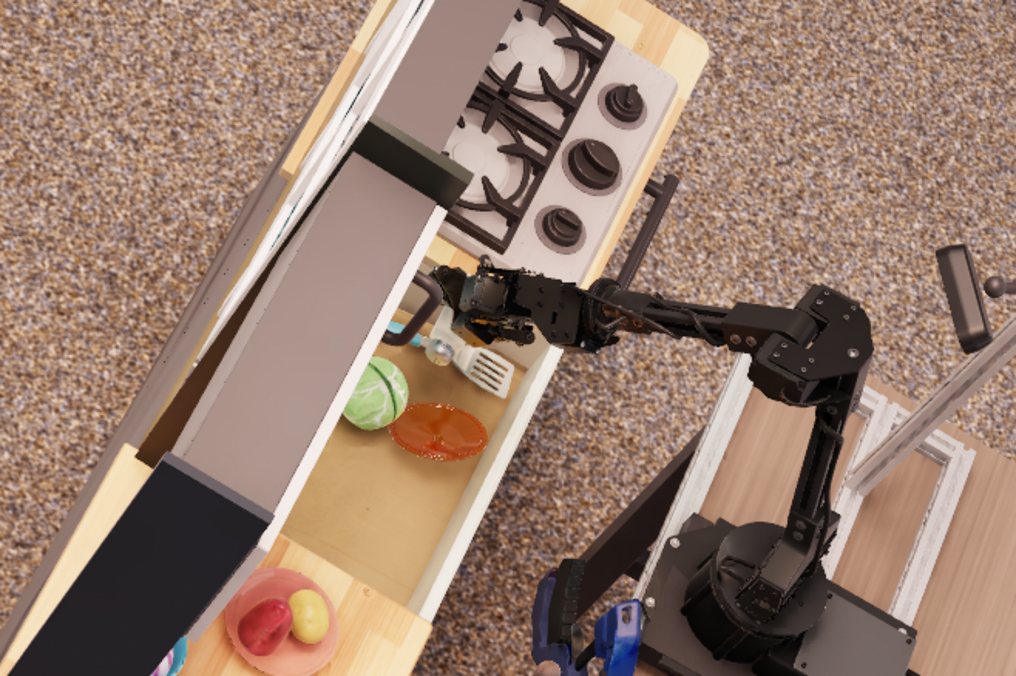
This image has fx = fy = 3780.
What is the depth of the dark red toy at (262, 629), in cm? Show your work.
Real size ≈ 5.1 cm
Opposite edges: (244, 648), (288, 604)
Size in the image = √((288 - 244)² + (648 - 604)²) = 62 px
Distance from the camera = focal length × real size / size in the image = 3780 × 5.1 / 62 = 310.9 cm
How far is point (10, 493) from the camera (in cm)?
360.1
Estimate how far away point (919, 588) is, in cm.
329.3
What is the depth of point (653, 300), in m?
2.978
